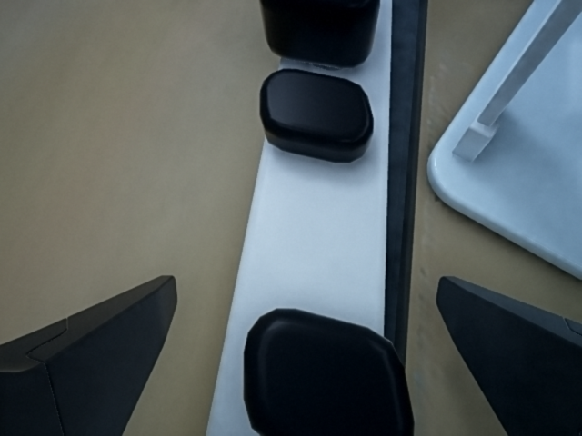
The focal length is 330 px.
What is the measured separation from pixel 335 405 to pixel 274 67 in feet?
0.58

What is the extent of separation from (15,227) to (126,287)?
0.07 metres

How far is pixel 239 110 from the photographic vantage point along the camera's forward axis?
0.18 metres

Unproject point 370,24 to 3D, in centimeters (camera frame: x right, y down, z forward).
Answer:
(3.0, -7.3, 12.4)

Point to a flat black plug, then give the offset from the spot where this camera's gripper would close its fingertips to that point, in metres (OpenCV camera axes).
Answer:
[342,129], offset (0.012, -0.055, 0.006)

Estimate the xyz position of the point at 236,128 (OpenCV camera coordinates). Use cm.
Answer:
(-2.9, -4.9, 17.9)

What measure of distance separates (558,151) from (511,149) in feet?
0.07

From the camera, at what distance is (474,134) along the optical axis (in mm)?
135

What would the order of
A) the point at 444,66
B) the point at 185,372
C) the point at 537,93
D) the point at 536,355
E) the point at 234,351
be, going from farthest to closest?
the point at 444,66, the point at 537,93, the point at 185,372, the point at 234,351, the point at 536,355

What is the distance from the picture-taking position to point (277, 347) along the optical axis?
81 mm

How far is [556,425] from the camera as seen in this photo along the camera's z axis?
0.218 ft

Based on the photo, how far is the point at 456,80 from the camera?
7.12 inches

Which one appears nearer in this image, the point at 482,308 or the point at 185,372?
the point at 482,308

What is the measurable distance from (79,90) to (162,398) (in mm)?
179

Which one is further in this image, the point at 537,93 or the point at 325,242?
the point at 537,93

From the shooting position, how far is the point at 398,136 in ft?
0.56

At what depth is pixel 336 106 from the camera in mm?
119

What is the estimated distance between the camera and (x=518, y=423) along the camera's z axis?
7.6 cm
